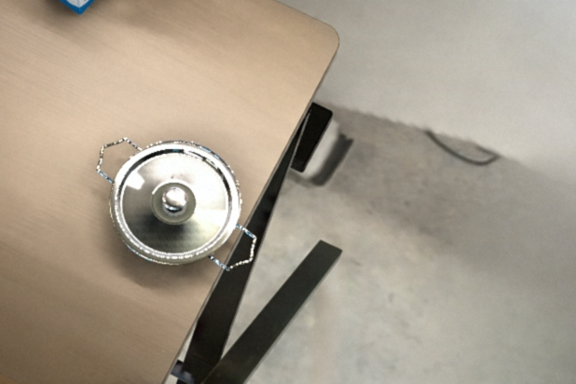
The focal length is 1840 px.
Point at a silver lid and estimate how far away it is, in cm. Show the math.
Location: (159, 223)
Endpoints: (129, 158), (218, 248)
Size in the image = √((218 − 129)² + (248 − 158)²) = 127 px
Physical size ≈ 9.9 cm
Depth = focal length × physical size / size in the image = 1840 × 9.9 / 127 = 143.4 cm
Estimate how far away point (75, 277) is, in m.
1.405
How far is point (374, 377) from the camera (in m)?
2.118
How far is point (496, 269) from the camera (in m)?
2.177
